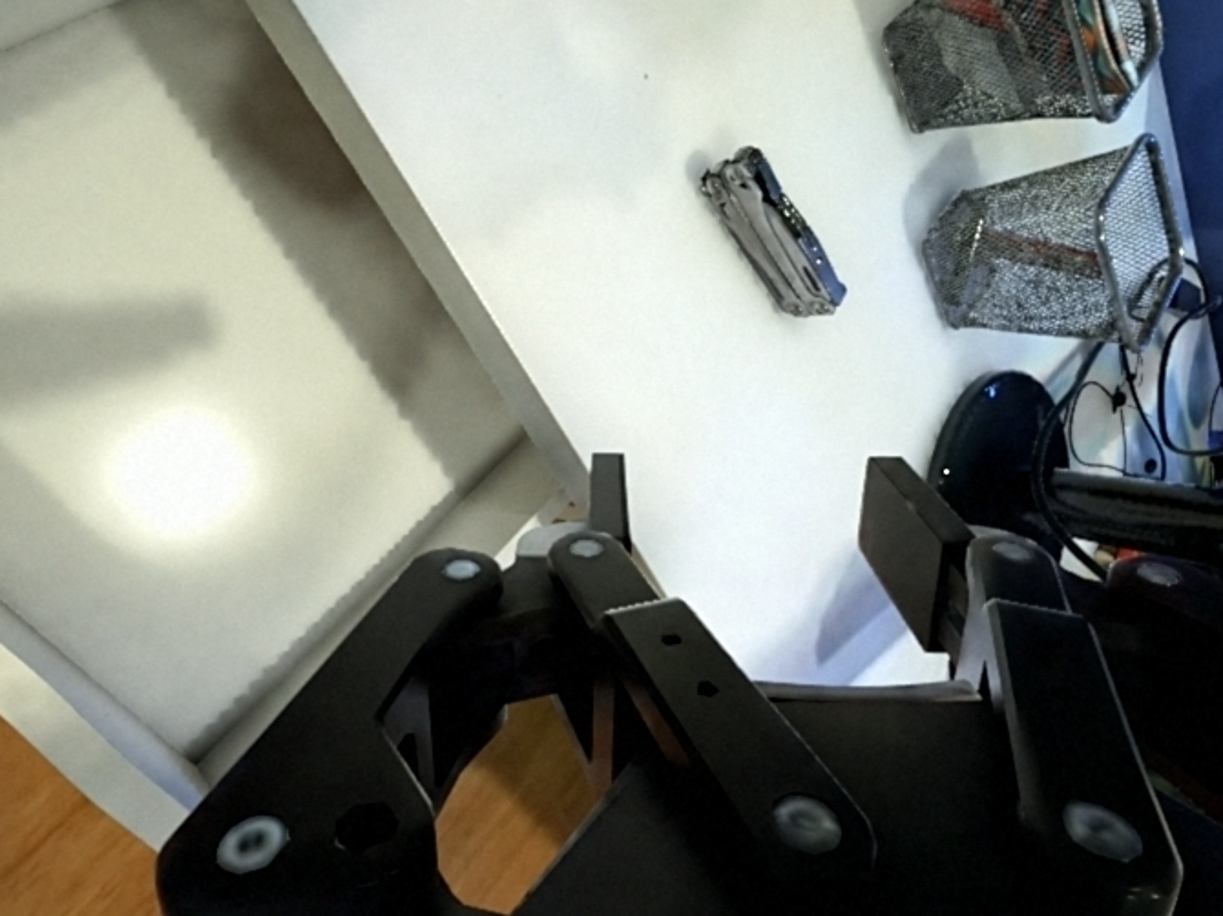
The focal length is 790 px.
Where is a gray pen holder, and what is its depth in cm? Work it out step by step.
Location: (937, 258)
Opposite edges: (1033, 171), (1088, 339)
Size in pixels = sqrt((1088 - 1033)**2 + (339 - 171)**2) = 177 px
Real size ~ 10.6 cm
Depth = focal length * real size / size in pixels = 790 * 10.6 / 177 = 47.3 cm
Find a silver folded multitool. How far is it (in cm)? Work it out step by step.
Location: (802, 260)
Opposite edges: (725, 158), (831, 315)
Size in pixels = sqrt((831 - 725)**2 + (315 - 158)**2) = 189 px
Real size ~ 9.4 cm
Depth = focal length * real size / size in pixels = 790 * 9.4 / 189 = 39.3 cm
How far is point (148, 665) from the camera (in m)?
0.364
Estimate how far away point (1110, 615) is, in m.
0.114
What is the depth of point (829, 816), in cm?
6.9
